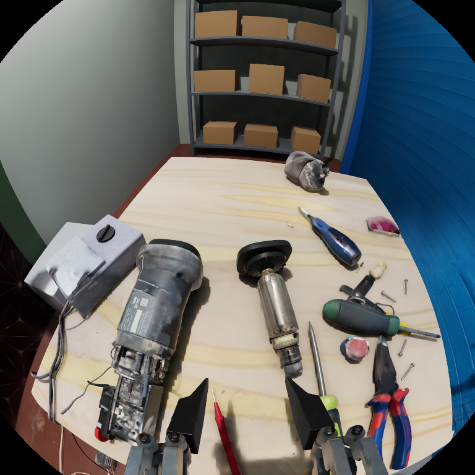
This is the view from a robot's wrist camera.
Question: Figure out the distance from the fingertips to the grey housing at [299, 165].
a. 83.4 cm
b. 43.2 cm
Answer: b.

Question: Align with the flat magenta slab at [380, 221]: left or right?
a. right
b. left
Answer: a.

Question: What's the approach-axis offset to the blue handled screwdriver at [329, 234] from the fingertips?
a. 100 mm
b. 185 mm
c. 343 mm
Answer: b.

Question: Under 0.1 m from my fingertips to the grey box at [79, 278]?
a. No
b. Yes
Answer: a.

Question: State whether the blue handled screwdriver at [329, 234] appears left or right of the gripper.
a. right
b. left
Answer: a.

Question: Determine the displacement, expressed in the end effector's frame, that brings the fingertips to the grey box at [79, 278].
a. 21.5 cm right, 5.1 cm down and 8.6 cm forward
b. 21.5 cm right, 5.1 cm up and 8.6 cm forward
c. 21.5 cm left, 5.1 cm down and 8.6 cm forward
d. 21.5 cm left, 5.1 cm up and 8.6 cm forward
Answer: d.

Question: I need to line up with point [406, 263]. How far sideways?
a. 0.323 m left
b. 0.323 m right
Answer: b.

